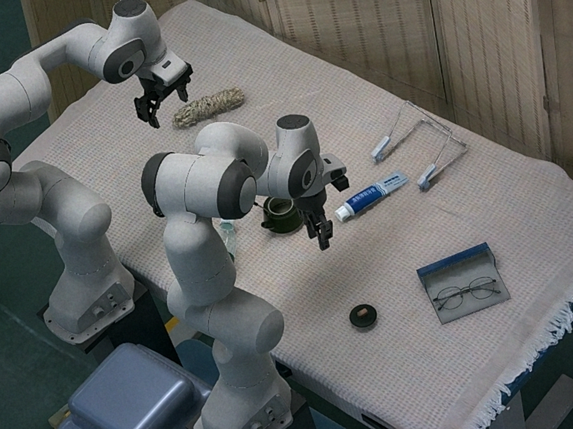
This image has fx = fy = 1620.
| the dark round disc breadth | 0.06 m. |
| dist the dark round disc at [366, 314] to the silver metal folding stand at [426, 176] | 0.39 m. |
